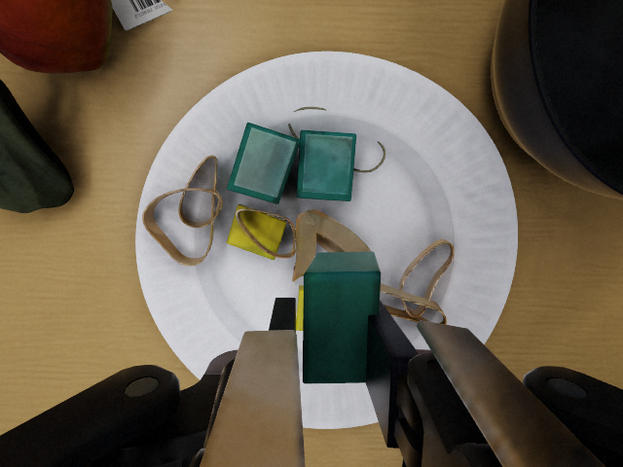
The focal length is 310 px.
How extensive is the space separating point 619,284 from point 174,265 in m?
0.294

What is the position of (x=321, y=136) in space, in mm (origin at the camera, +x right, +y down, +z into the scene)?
(5, -53, 171)

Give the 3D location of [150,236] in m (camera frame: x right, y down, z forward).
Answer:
(-0.095, 0.002, 0.178)

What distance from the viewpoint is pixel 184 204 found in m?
0.181

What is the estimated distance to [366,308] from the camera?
88mm

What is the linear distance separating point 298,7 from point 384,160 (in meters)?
0.106

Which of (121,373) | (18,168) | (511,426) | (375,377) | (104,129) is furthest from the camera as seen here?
(104,129)

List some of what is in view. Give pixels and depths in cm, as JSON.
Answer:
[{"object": "rubber band", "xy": [328, 229], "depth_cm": 18.4}, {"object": "teal block", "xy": [345, 332], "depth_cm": 8.9}]

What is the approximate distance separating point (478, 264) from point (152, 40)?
0.239 meters

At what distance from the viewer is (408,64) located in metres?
0.194

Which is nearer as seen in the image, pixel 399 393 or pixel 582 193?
pixel 399 393

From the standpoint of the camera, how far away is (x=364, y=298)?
3.46 inches

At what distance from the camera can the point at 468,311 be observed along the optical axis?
0.195m

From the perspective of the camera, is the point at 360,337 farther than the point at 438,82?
No

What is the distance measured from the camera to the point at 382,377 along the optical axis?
0.243ft

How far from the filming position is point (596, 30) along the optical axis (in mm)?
192

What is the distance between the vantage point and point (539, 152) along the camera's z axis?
0.160m

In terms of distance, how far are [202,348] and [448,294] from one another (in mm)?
156
